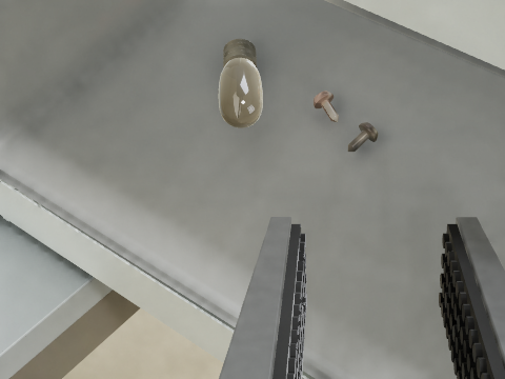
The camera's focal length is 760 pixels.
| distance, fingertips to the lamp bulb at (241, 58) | 6.6 inches |
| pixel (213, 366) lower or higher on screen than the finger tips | lower |
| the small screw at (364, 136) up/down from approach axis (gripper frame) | 0.7 inches down |
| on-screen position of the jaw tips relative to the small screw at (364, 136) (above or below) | below |
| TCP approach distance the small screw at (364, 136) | 5.4 inches |
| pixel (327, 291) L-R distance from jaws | 0.4 inches left |
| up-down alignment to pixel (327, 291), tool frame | 2.2 inches down |
